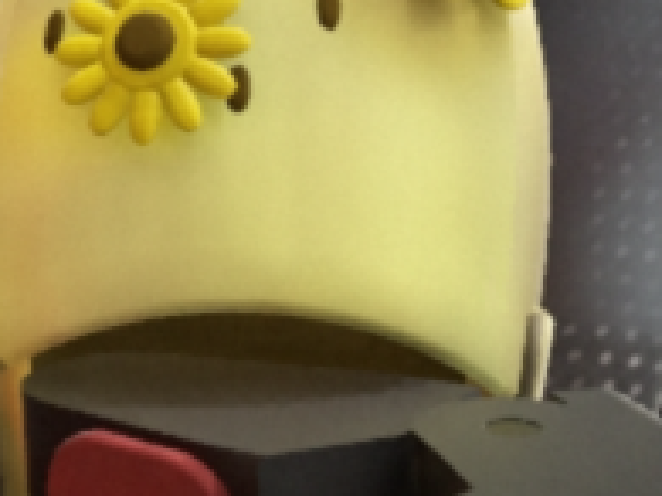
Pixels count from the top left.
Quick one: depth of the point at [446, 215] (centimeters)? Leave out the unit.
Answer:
18
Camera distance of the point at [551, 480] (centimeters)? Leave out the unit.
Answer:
14
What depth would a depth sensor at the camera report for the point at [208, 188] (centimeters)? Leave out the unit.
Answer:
17
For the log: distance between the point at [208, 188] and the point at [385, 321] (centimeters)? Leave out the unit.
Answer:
3
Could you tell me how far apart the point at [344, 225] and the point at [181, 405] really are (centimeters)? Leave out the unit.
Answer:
3
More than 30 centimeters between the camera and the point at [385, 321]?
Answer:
no
